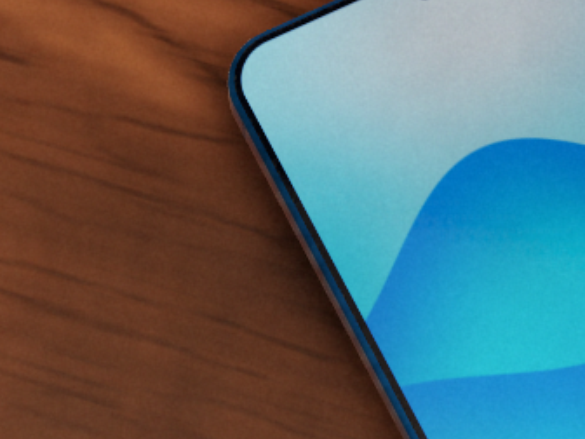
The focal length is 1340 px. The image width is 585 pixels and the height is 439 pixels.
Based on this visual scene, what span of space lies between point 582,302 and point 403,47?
0.168 ft

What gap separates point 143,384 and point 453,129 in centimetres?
6.5

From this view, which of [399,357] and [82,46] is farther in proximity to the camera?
[82,46]

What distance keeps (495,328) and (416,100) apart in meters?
0.04

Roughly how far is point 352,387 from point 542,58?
6.3 centimetres

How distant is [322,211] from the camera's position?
0.21m

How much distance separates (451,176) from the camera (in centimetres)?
21.7

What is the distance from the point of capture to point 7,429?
0.696 ft

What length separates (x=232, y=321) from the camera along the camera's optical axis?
21.8cm

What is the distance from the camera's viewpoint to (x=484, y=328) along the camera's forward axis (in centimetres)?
20.9

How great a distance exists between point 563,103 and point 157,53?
7.0 centimetres

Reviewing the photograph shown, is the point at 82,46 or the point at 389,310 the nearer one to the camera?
the point at 389,310

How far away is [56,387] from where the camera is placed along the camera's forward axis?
0.21 metres

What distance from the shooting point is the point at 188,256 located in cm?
22.2

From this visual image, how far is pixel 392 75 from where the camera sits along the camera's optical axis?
223 millimetres

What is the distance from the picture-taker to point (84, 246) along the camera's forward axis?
0.22m

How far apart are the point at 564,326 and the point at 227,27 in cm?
7.8

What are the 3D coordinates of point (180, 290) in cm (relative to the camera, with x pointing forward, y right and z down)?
(22.0, -1.8, 1.2)

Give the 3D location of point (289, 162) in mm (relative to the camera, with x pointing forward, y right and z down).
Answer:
(217, 0, -9)

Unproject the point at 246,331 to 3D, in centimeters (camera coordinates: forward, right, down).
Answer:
(21.8, -0.7, 1.8)
